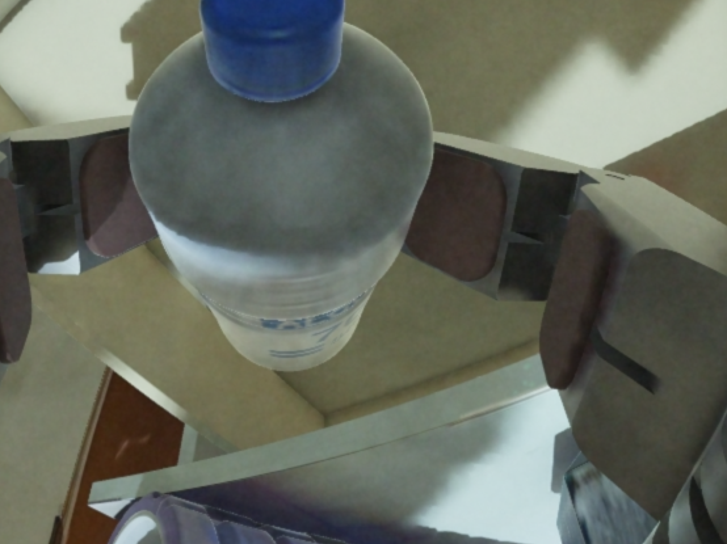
What's the distance to the clear bottle located at (268, 273) from the camera position?
8.9 cm
I'm trying to tell which is farther from the camera, the spot at (232, 247) or the spot at (416, 460).
the spot at (416, 460)
Judge whether the spot at (280, 442) lies more than 16 cm away from the camera.
yes
The spot at (540, 173) is how far from the clear bottle located at (268, 273)?
6.3 cm
How far from the camera would you say the spot at (540, 173) is?
10.5 cm
